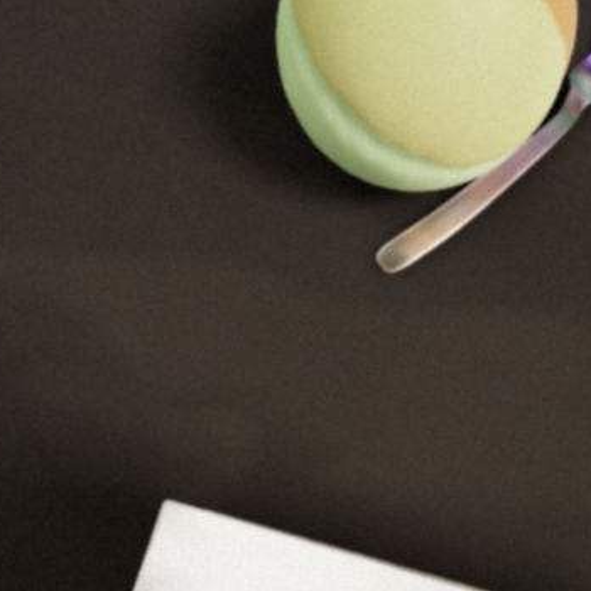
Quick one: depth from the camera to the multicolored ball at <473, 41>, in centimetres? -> 20.2 cm, roughly.
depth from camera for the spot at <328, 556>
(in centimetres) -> Around 14.7 cm.
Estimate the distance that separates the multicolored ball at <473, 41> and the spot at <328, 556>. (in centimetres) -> I'd say 15.5 cm.
